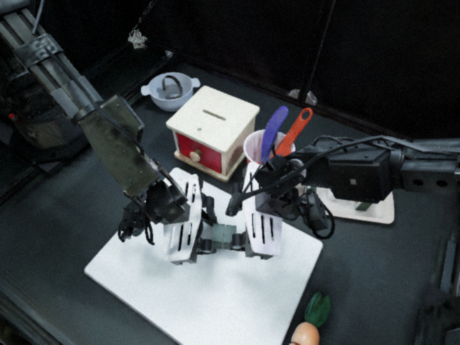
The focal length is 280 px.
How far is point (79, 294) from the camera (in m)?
0.488
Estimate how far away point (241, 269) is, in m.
0.508
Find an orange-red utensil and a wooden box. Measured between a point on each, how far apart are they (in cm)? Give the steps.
Orange-red utensil: pixel (291, 135), depth ≈ 53.6 cm
Wooden box: pixel (218, 126), depth ≈ 57.1 cm
Offset across the image ≈ 14.4 cm
Depth offset = 57.1 - 53.6 = 3.5 cm
Straight-line distance = sqrt(offset across the image^2 + depth offset^2) = sqrt(14.4^2 + 3.5^2) = 14.8 cm
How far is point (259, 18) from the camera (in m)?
0.667
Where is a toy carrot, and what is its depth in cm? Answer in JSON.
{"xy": [318, 305], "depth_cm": 45.5}
